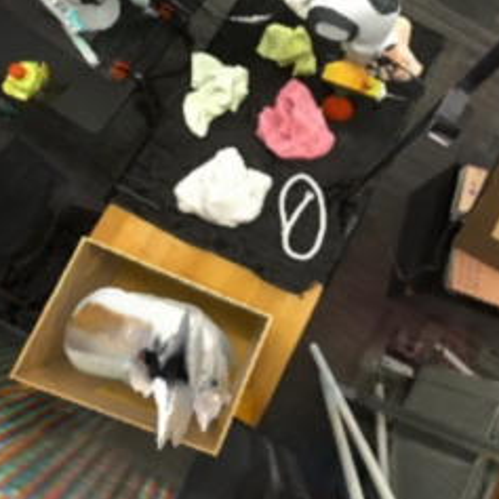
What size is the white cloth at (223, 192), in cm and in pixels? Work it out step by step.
Real size ≈ 19.9 cm
Endpoints: (195, 169), (254, 217)
Size in the image = √((254 - 195)² + (217 - 169)²) = 76 px
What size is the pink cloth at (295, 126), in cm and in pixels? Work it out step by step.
Real size ≈ 18.7 cm
Endpoints: (274, 105), (323, 154)
Size in the image = √((323 - 274)² + (154 - 105)²) = 69 px
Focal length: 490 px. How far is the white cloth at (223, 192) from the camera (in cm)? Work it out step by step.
Distance from the camera = focal length × real size / size in the image = 490 × 19.9 / 76 = 128.3 cm
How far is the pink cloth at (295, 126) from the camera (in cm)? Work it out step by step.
Distance from the camera = focal length × real size / size in the image = 490 × 18.7 / 69 = 132.8 cm
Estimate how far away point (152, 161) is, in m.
1.29
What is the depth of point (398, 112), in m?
1.39
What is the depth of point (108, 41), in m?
1.40
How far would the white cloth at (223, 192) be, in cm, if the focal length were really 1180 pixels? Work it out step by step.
Distance from the camera = focal length × real size / size in the image = 1180 × 19.9 / 76 = 309.0 cm
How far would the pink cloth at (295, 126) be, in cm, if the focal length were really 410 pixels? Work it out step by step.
Distance from the camera = focal length × real size / size in the image = 410 × 18.7 / 69 = 111.1 cm
